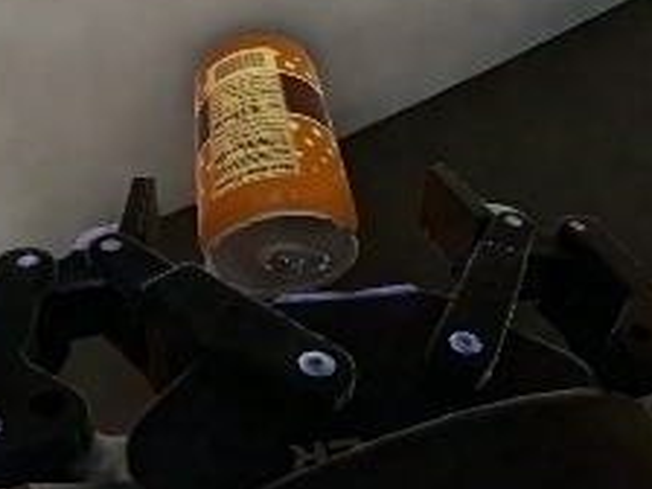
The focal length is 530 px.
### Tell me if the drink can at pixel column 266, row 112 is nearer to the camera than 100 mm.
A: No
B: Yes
A

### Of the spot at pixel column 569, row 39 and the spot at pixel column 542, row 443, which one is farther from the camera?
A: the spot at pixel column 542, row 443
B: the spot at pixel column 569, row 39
B

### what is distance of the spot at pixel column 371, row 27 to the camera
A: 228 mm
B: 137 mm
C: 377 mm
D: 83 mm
A

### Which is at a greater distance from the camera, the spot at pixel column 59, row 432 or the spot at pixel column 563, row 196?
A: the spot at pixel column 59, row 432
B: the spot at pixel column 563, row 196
B

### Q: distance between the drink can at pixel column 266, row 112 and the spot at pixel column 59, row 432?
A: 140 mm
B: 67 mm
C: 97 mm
A

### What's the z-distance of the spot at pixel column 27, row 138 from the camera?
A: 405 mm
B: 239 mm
B

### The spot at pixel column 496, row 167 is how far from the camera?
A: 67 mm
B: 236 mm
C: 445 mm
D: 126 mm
B

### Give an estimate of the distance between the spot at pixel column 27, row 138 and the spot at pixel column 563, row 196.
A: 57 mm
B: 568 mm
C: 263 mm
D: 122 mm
C

